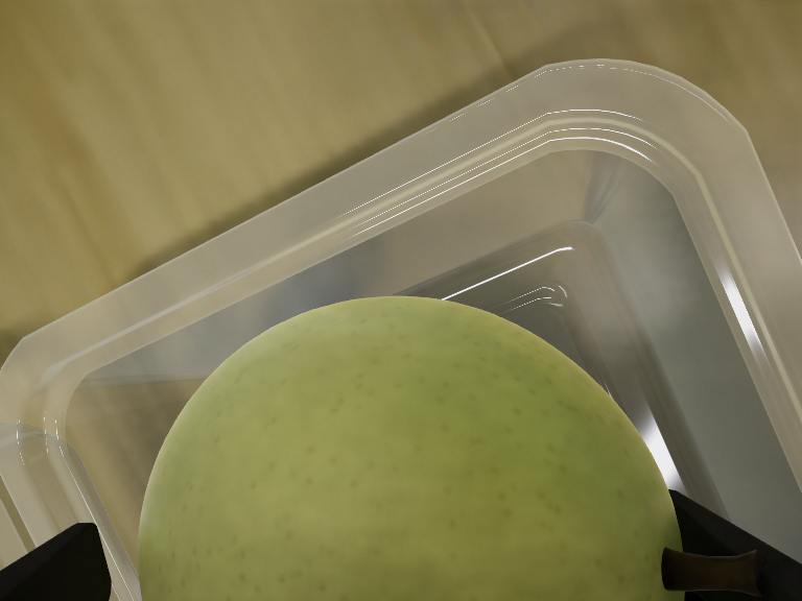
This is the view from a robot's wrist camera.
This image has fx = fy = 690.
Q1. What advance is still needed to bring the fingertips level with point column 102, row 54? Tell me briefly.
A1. I'd say 8cm.

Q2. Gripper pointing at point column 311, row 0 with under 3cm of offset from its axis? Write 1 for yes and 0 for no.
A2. 0

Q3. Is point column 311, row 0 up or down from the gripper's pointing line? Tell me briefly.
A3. The gripper should go up.

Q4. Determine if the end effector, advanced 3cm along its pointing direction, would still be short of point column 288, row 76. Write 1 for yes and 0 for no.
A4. 1

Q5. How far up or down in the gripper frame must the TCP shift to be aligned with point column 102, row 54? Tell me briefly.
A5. Target offset 7cm up.

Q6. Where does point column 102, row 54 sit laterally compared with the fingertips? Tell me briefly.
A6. That's 6cm left.

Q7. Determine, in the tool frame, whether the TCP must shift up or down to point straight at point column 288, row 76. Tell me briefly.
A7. Move up.

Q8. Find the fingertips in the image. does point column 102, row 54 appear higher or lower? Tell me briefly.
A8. Point column 102, row 54 is higher in the image.

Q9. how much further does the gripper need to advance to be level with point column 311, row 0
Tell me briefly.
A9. Roughly 7cm.

